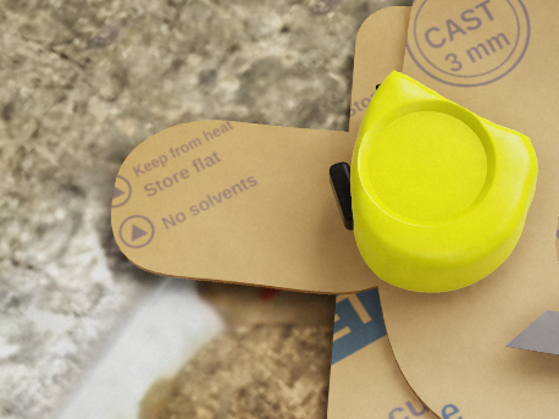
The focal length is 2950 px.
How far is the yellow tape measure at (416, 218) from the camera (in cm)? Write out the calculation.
Actual size ≈ 7.7 cm
Opposite edges: (385, 280), (470, 111)
Size in the image = √((470 − 385)² + (280 − 111)²) = 189 px
Distance = focal length × actual size / size in the image = 2950 × 7.7 / 189 = 120.2 cm
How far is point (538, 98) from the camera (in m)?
1.237
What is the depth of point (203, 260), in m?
1.222
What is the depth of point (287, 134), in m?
1.239
